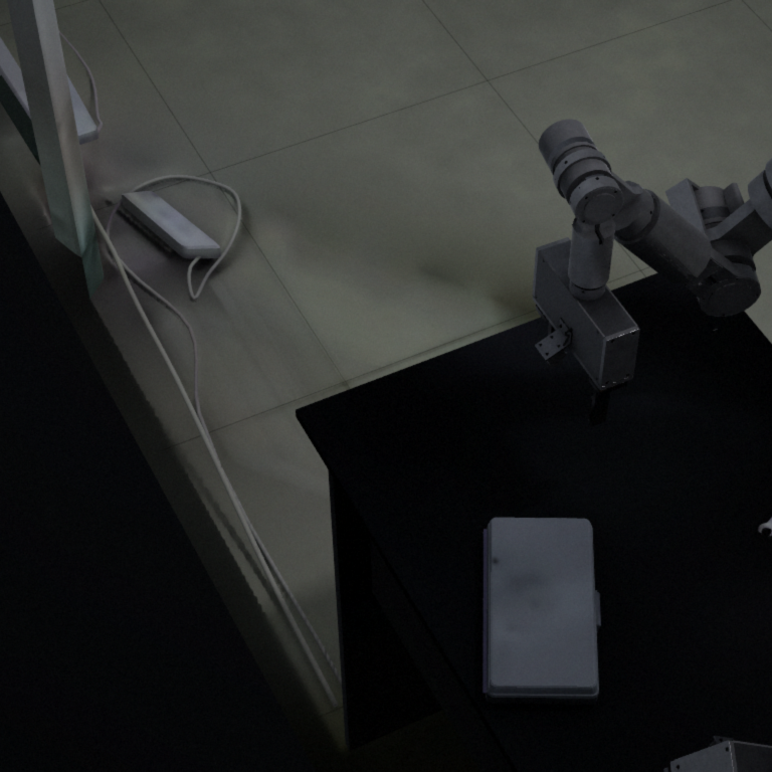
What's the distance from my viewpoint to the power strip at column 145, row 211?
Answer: 3.82 metres
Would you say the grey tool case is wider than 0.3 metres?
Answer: no
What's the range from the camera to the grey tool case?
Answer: 2.32 metres
